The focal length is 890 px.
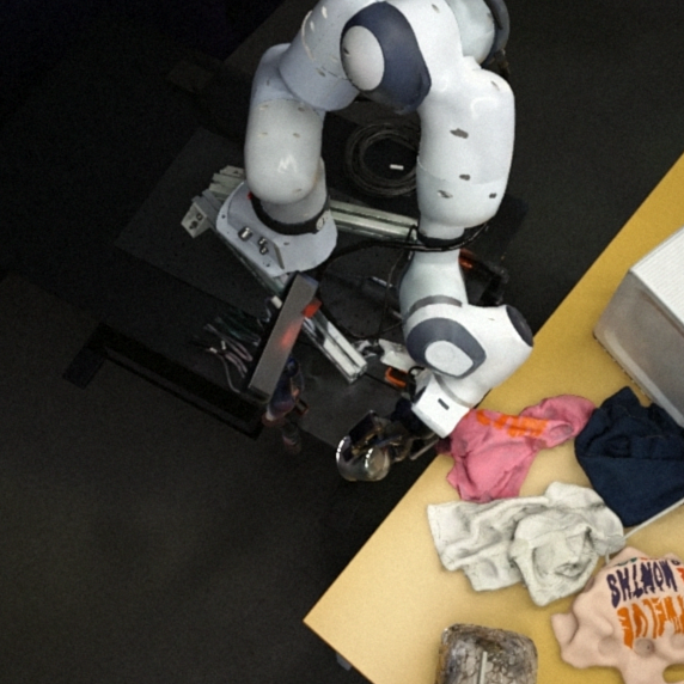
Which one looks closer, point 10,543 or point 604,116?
point 10,543

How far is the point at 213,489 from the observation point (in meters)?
2.278

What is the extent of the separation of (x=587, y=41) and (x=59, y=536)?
217.6 cm

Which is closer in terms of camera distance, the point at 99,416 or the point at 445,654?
the point at 445,654

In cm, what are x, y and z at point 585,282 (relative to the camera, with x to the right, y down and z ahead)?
(46.0, -11.2, 168.4)

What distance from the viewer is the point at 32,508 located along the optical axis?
2260mm

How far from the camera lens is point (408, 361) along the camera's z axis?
1.326 meters

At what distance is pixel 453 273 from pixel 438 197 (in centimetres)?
23.0

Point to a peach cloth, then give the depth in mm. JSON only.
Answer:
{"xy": [599, 624], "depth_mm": 1381}

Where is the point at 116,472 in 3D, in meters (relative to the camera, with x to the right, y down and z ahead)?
(-0.586, 0.340, 2.296)

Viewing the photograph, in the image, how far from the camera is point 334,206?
1.648 metres

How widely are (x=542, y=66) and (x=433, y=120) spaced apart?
1.973m

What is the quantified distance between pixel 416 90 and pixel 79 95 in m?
1.060

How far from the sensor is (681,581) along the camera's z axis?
54.92 inches

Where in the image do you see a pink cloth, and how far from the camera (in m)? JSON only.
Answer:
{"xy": [496, 465], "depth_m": 1.501}

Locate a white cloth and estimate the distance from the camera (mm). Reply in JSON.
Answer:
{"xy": [542, 533], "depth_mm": 1437}

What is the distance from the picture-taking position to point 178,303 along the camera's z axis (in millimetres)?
1628

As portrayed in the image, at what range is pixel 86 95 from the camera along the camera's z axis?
71.13 inches

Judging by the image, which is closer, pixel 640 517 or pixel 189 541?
pixel 640 517

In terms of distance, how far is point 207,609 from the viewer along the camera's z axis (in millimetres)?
2161
